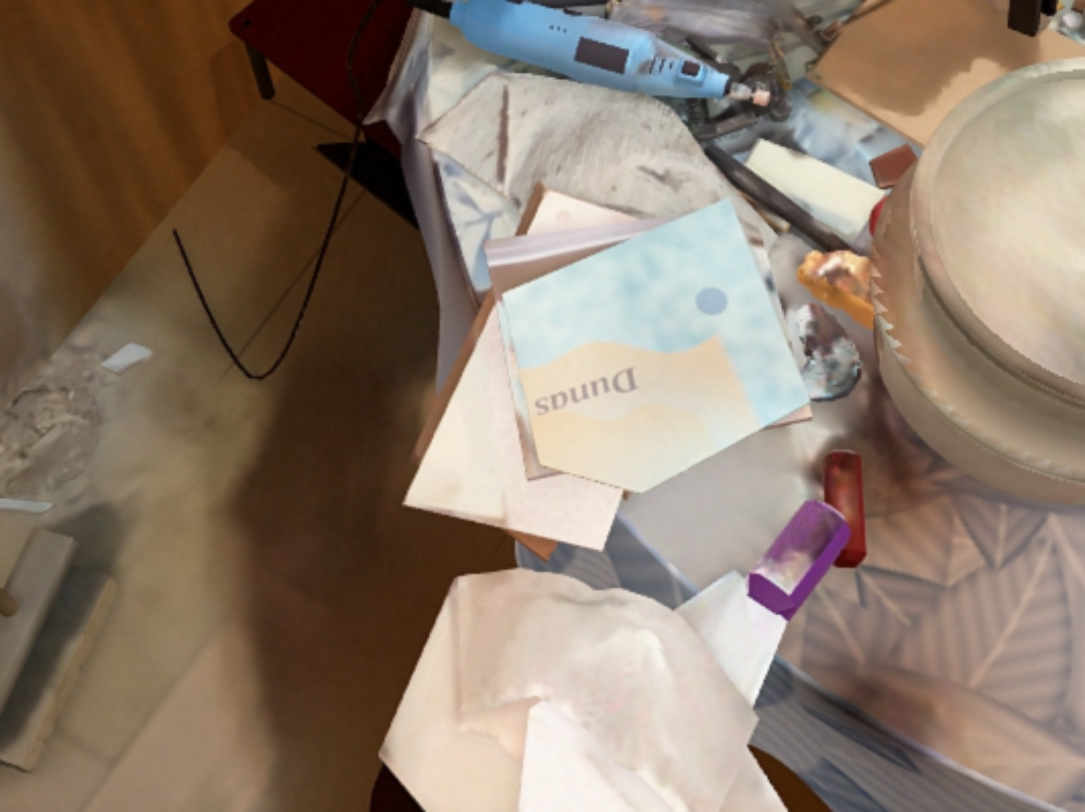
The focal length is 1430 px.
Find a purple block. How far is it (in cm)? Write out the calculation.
Location: (821, 542)
Endpoints: (761, 606), (836, 510)
Span in the image = sqrt((836 - 761)^2 + (606 - 510)^2) = 122 px
Physical span ≈ 7.1 cm
Depth = focal length * physical span / span in the image = 1430 * 7.1 / 122 = 83.2 cm
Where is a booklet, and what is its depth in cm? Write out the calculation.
Location: (644, 351)
Endpoints: (527, 412), (773, 308)
Span in the image = sqrt((773 - 527)^2 + (412 - 308)^2) = 267 px
Physical span ≈ 16.6 cm
Depth = focal length * physical span / span in the image = 1430 * 16.6 / 267 = 88.9 cm
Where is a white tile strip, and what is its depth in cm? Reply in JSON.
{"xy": [796, 176], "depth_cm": 97.9}
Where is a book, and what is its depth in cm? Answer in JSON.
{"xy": [528, 257], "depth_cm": 91.4}
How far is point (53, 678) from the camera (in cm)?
160.1
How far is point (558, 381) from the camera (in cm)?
86.8
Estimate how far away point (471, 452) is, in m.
0.881
